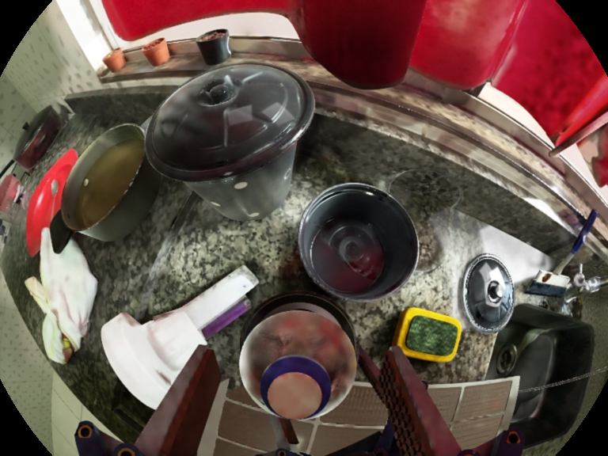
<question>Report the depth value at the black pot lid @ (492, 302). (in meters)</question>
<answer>0.270 m.</answer>
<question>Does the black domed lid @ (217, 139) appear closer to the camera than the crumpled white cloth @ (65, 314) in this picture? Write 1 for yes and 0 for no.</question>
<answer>1</answer>
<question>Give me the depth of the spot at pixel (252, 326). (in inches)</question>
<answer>6.0 in.</answer>
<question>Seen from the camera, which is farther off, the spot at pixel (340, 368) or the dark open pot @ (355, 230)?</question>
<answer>The dark open pot @ (355, 230).</answer>
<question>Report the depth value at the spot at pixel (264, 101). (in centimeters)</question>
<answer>18.8 cm.</answer>
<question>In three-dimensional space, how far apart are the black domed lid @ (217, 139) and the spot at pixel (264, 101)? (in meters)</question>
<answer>0.056 m.</answer>
